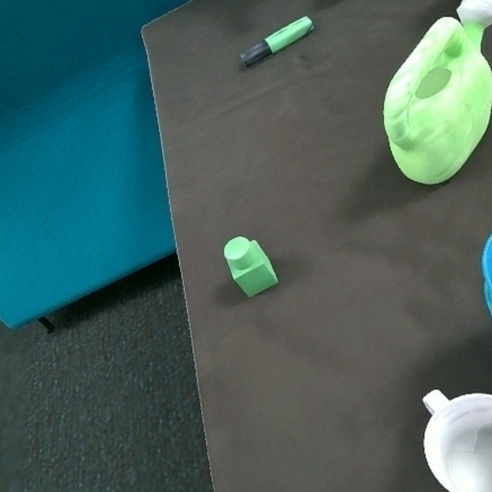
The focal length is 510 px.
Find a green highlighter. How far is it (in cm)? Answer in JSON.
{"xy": [276, 45], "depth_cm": 69.2}
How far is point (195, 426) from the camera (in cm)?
106.8
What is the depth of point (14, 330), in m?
1.432
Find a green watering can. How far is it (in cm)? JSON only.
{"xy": [427, 101], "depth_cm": 42.6}
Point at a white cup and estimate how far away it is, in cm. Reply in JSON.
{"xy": [468, 456], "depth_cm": 34.1}
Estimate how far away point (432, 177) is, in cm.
46.3
